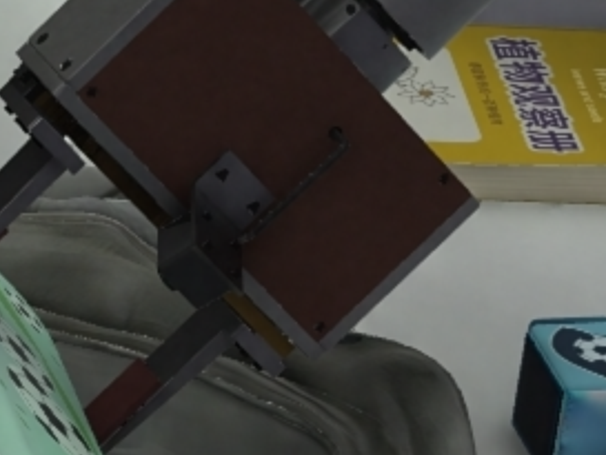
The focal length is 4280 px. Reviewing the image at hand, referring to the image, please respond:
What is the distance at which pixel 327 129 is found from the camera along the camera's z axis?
1.494 metres

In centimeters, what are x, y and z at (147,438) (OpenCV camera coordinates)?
(-5.8, 7.9, 159.3)

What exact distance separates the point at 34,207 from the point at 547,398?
0.694ft

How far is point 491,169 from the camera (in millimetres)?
1857

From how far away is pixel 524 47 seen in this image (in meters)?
1.967

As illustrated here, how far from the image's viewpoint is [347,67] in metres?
1.488

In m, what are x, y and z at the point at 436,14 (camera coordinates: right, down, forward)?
(0.046, -0.074, 1.488)

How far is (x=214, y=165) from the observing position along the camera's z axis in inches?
58.30

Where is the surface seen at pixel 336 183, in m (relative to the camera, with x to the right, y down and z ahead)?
(0.012, -0.016, 1.504)

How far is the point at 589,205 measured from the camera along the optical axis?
73.65 inches

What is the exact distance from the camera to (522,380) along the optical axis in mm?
1678

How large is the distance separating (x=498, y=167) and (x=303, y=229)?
0.362m

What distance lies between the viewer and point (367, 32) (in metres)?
1.486

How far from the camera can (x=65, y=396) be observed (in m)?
1.512

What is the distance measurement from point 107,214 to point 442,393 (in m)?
0.161

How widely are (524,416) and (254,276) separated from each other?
8.18 inches
